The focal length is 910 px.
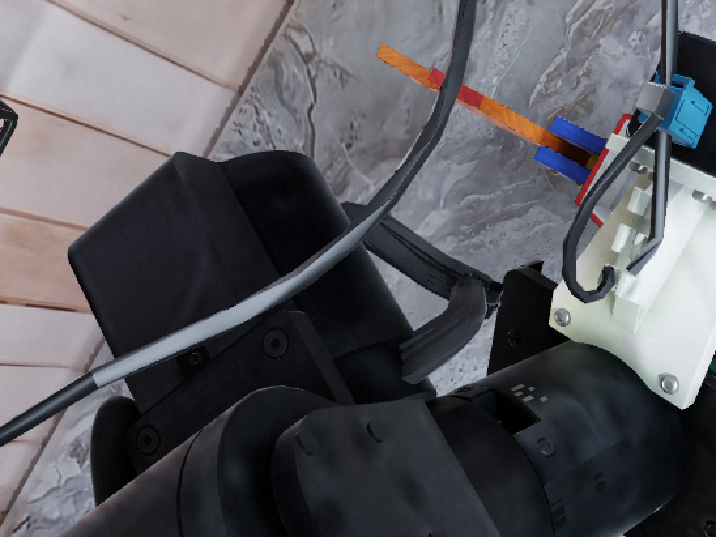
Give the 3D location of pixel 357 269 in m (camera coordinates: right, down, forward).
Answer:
(0.001, 0.000, 0.229)

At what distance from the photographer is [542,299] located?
27.8 cm

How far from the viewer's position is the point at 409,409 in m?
0.18

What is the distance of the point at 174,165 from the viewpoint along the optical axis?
212mm

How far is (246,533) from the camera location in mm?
129

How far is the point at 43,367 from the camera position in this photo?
734 mm

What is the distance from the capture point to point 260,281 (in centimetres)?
21.0

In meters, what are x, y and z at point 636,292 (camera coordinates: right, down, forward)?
(0.075, 0.006, 0.235)

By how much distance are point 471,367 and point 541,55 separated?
20.3 centimetres

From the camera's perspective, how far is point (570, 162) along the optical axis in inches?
18.23

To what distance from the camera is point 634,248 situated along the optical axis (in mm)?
228

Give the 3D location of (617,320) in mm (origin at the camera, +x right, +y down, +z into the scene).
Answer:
(73, 15, 248)

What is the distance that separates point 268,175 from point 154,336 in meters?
0.05

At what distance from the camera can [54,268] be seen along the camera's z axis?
27.26 inches
